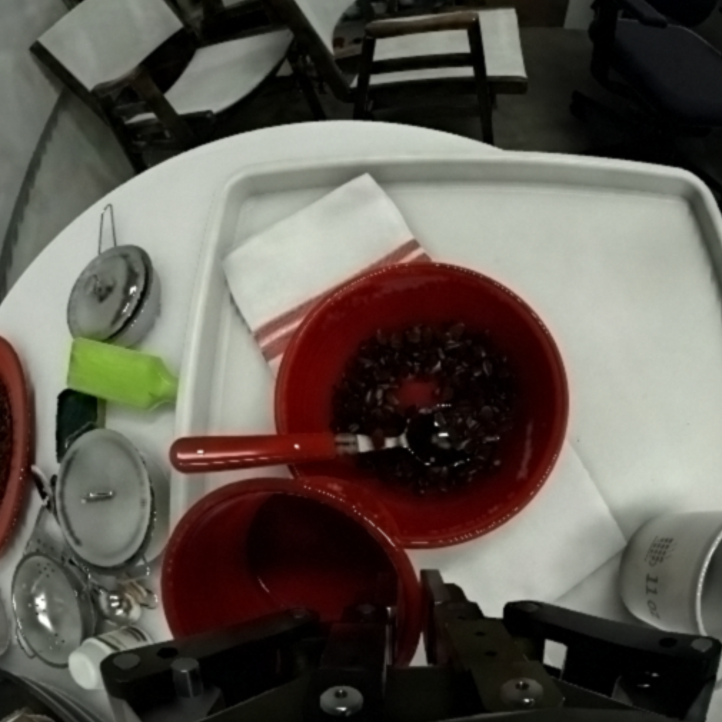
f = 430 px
I'd like the distance from the camera to the office chair at (671, 82). Answer in meters. Tell me briefly. Answer: The camera is 0.701 m from the office chair at (671, 82).
distance camera the surface at (679, 140)
Answer in meters. Tell me briefly. Answer: It's 1.199 m away.
From the camera, how far is the surface at (655, 159) in meters? Tell me briefly. Answer: It's roughly 0.860 m from the lens.
From the camera's point of view, is the round metal kitchenware at (115, 276) more than 0.17 m away? Answer: Yes.
